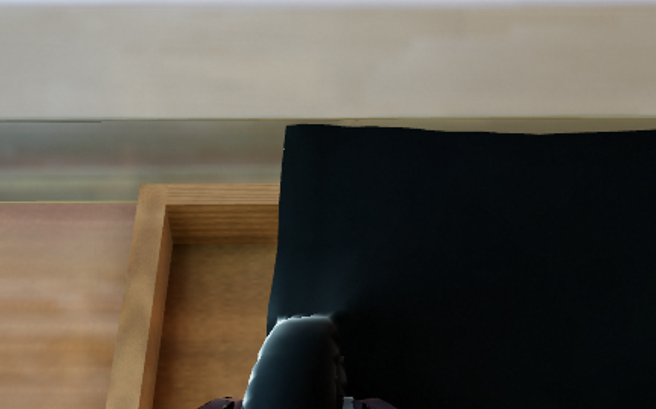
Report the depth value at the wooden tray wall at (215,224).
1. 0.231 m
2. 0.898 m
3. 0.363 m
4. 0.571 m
3

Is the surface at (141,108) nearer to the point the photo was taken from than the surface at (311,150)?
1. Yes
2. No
2

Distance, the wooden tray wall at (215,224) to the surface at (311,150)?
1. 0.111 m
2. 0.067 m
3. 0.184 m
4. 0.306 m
3

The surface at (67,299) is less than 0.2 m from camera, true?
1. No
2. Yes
1

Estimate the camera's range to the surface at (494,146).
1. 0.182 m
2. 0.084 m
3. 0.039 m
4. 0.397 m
1

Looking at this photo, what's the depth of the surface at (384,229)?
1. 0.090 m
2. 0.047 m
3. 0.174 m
3

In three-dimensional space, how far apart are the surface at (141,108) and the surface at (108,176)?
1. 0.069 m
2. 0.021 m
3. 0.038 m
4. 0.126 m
3

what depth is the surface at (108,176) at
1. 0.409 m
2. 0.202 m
1

